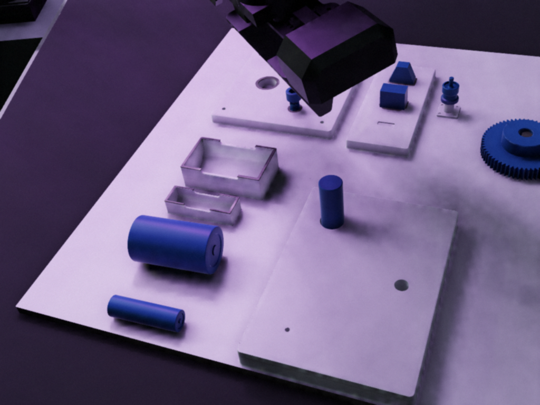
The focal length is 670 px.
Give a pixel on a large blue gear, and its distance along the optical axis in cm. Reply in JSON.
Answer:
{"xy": [512, 151], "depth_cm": 50.1}

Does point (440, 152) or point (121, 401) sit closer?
point (121, 401)

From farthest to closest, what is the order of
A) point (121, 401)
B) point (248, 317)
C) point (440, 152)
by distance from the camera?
point (440, 152), point (248, 317), point (121, 401)

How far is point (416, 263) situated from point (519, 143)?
13.8 cm

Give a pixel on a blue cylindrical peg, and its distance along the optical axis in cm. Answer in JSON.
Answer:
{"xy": [326, 191], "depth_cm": 43.8}

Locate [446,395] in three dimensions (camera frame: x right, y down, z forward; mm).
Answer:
(99, 108, 377)

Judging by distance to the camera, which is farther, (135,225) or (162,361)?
(135,225)

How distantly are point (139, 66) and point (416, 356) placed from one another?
43.9cm

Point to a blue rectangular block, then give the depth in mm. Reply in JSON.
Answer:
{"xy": [394, 100], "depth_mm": 556}

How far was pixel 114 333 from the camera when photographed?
1.421 ft

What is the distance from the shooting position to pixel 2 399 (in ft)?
1.36

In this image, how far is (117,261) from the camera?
48.0 centimetres

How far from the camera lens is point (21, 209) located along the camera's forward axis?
0.54 metres

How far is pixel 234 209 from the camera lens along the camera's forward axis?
1.612 ft

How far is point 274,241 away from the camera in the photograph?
18.81 inches

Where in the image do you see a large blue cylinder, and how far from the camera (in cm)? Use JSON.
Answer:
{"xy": [184, 243], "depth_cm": 44.3}

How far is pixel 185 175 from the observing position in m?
0.52

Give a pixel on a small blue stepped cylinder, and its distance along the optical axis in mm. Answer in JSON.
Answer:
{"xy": [448, 91], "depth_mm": 544}

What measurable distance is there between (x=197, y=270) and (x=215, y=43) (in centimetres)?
33.2

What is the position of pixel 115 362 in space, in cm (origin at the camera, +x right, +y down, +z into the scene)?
(-9.8, 10.2, 42.5)

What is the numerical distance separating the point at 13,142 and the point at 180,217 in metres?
0.21

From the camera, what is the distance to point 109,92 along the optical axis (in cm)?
65.7
